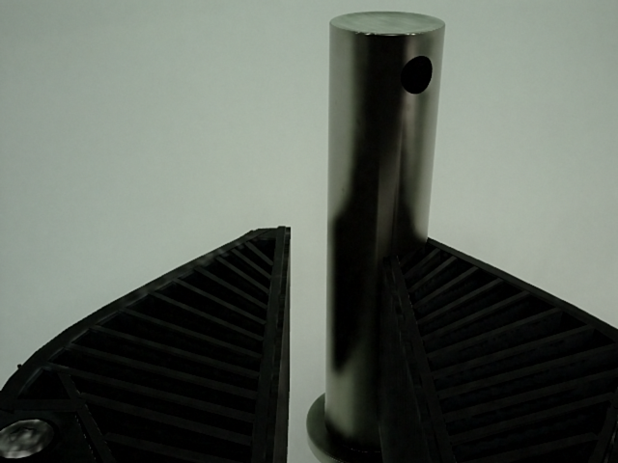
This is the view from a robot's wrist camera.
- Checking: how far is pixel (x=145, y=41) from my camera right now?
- 191 mm.
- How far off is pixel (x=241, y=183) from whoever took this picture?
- 180 mm.
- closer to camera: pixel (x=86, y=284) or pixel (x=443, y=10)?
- Pixel (x=86, y=284).
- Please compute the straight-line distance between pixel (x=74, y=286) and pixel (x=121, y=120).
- 45 mm.
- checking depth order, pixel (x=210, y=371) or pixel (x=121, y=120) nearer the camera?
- Pixel (x=210, y=371).
